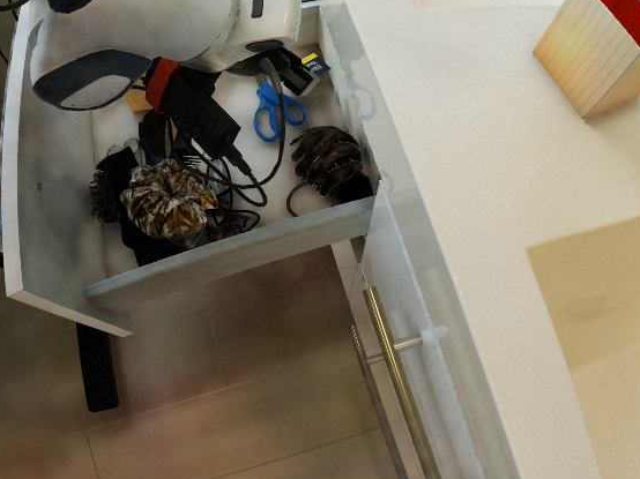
how far is it the scrunchie at (161, 212) to point (16, 431)

1009 mm

Distance to the scrunchie at (161, 212) exceeds distance to the small box at (608, 60) by how much?

234 mm

Checking: how far is point (326, 144) from my camera right now?

527 mm

From the camera, how far is point (302, 152)?

544 mm

Distance of point (397, 461) from the lens?

530 mm

